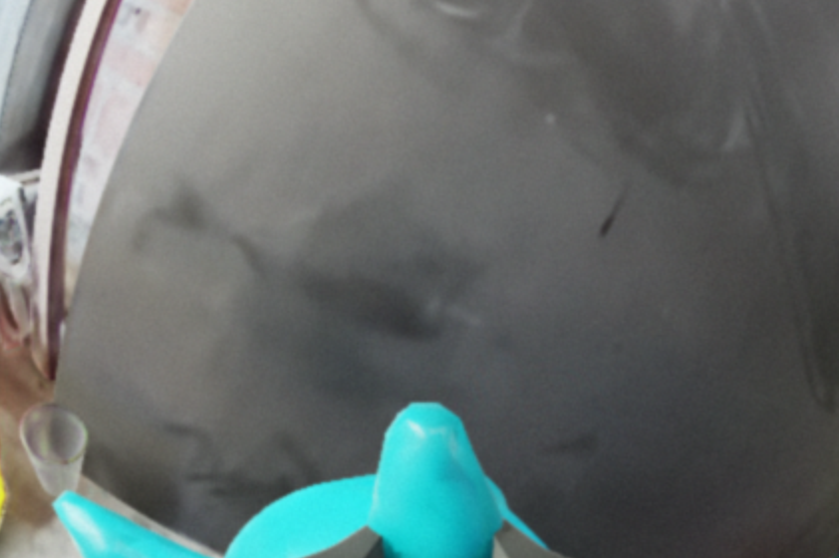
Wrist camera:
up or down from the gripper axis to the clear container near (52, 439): down
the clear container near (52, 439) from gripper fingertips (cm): 44.8
